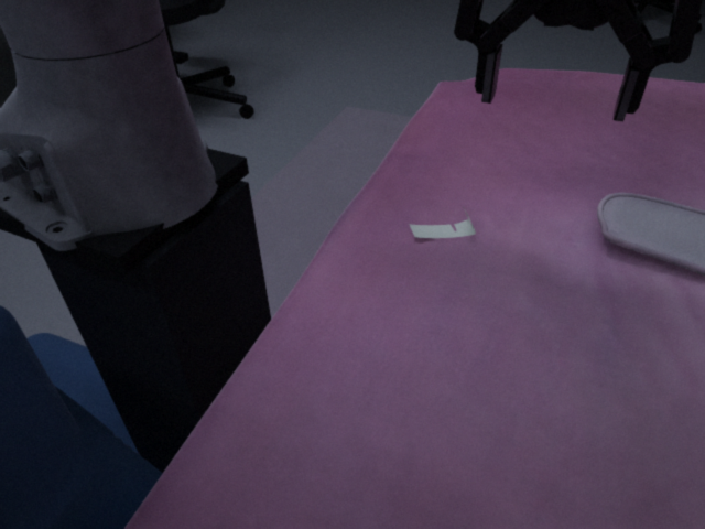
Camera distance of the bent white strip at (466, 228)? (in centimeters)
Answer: 47.1 cm
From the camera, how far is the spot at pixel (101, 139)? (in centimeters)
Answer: 41.6 cm
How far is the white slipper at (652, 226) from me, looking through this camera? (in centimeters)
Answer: 44.8 cm
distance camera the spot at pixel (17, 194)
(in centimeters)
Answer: 49.7 cm
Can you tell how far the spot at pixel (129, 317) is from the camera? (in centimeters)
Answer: 51.4 cm
